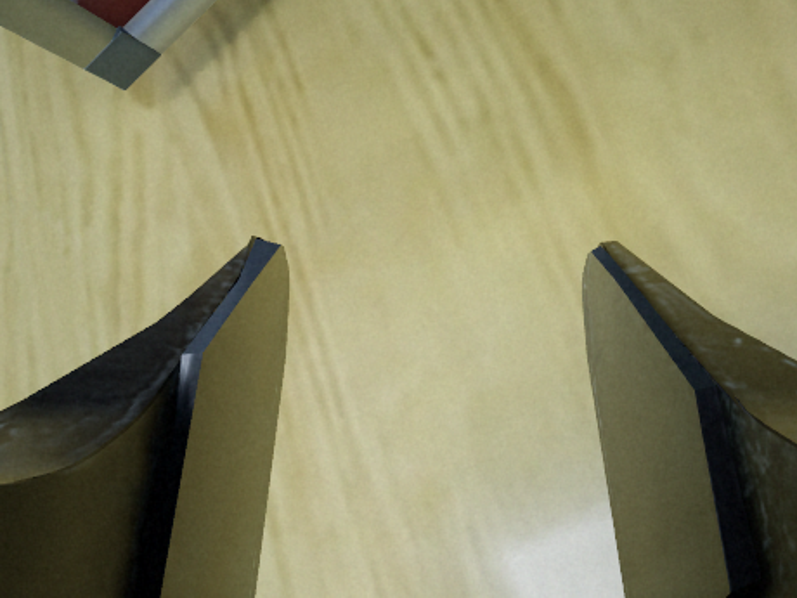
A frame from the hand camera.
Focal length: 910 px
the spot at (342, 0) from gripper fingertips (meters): 0.184
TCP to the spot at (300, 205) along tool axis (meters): 0.095
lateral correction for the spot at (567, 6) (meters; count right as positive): 0.041
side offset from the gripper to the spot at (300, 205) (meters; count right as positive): -0.043
